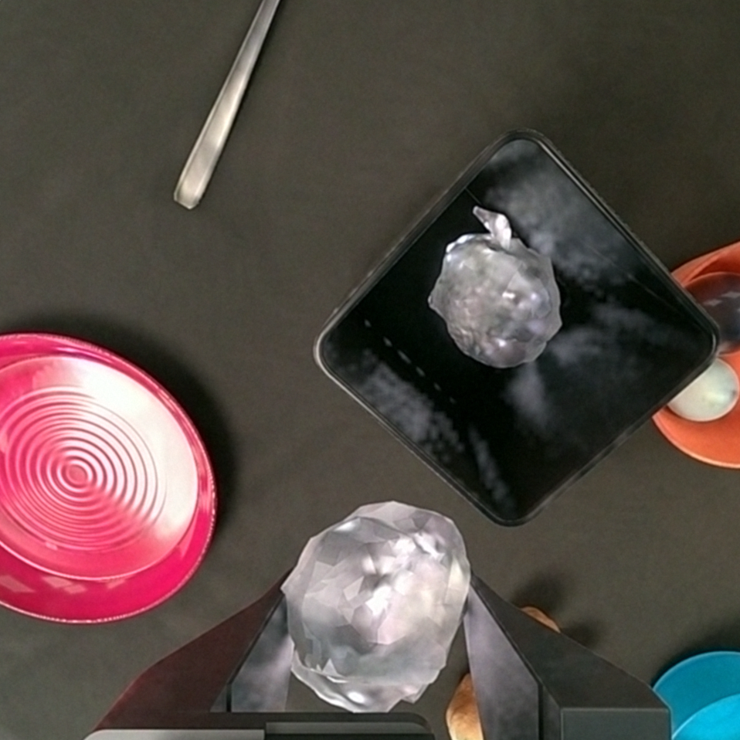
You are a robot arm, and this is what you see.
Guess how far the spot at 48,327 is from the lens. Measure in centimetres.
30.3 centimetres.
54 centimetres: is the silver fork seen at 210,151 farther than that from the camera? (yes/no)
No.
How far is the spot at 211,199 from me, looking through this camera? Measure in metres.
0.283 metres.
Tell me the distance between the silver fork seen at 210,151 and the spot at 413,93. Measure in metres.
0.109 metres.
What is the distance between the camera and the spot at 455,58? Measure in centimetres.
26.2 centimetres.
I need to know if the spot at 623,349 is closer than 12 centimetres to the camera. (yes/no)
No.
